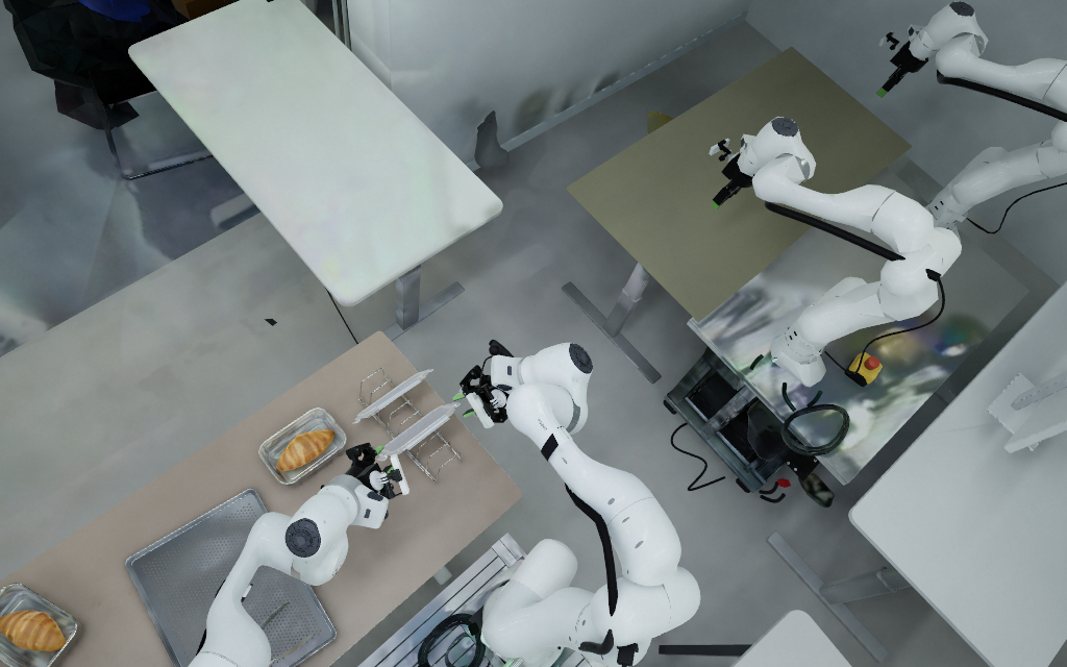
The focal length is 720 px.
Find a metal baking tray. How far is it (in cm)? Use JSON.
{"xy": [135, 564], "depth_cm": 162.6}
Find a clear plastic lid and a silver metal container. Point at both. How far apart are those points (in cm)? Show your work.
Clear plastic lid: at (446, 411), depth: about 177.7 cm
Silver metal container: at (275, 446), depth: about 179.1 cm
Offset in the image plane: about 43.4 cm
Depth offset = 179.1 - 177.7 = 1.4 cm
Distance = sqrt(offset in the image plane^2 + depth offset^2) = sqrt(43.4^2 + 1.4^2) = 43.4 cm
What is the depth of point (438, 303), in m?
2.987
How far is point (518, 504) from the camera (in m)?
2.665
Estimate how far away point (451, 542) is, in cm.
175.8
